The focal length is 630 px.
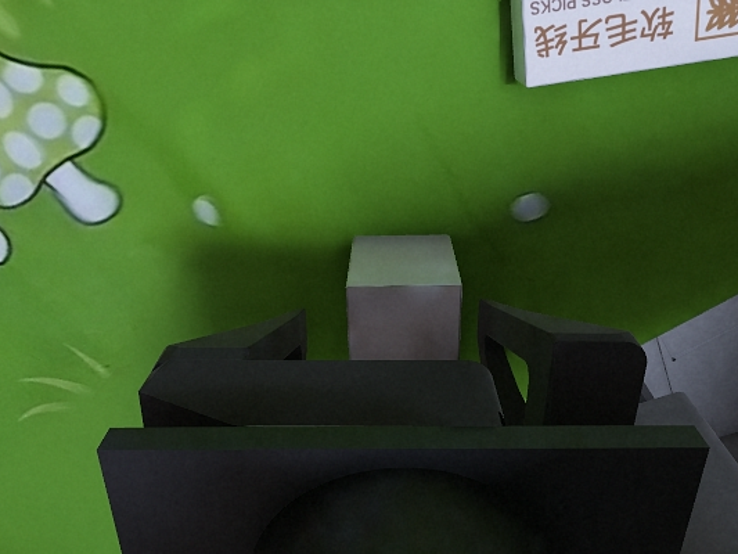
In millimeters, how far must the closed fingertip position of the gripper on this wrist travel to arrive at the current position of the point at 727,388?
608

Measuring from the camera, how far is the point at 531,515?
111mm

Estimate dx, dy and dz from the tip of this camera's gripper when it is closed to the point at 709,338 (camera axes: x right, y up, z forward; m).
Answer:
(0.347, -0.049, 0.439)

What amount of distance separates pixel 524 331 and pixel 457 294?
0.041 metres

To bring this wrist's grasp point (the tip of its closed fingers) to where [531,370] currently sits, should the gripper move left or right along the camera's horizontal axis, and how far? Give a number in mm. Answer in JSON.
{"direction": "right", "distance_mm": 30}

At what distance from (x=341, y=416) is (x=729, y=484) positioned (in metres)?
0.450

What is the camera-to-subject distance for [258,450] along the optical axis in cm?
10.5

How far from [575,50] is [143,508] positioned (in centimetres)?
16.3

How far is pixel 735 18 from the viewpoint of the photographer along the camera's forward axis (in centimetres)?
17.9

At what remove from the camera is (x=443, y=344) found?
0.648ft

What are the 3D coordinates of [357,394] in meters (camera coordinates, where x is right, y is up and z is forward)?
(-0.002, -0.023, 0.123)

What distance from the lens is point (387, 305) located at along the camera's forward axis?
0.632 ft

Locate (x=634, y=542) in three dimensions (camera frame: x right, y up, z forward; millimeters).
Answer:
(48, -48, 113)

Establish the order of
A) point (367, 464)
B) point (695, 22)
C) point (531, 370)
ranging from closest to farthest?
point (367, 464)
point (531, 370)
point (695, 22)

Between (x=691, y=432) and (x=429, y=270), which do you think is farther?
(x=429, y=270)

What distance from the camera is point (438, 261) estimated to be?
0.206 m

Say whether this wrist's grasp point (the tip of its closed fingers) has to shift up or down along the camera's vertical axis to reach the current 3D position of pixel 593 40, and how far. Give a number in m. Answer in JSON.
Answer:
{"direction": "up", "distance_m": 0.084}

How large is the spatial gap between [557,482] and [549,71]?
0.126 metres

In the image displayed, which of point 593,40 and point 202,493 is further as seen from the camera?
point 593,40

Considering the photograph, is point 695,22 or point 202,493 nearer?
point 202,493

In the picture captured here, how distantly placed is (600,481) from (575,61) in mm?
127

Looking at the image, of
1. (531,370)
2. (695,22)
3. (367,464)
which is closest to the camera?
(367,464)

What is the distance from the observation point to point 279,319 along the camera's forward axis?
180 mm

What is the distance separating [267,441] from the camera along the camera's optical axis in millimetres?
107

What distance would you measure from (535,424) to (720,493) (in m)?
0.396

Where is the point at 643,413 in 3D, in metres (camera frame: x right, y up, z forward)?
(0.241, -0.120, 0.550)

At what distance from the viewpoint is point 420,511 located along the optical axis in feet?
0.320
